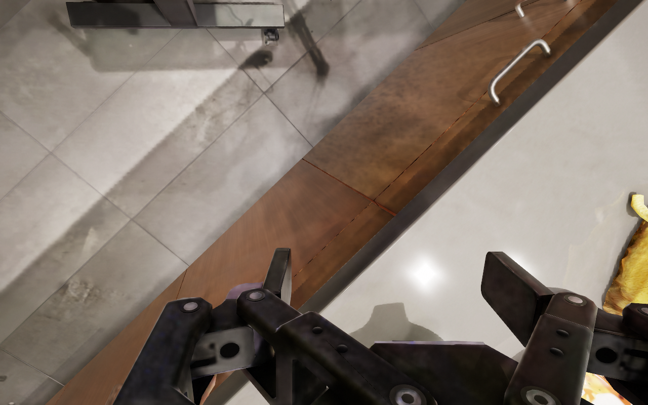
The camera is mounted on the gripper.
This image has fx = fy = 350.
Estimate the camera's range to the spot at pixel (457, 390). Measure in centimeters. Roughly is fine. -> About 8cm.
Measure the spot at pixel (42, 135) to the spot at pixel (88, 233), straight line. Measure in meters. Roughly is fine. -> About 0.33m.
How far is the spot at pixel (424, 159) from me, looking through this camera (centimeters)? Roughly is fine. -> About 51cm.
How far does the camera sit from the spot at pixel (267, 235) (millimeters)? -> About 787mm.
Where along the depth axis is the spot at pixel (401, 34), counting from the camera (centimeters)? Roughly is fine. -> About 124cm.
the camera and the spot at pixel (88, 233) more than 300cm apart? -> No.
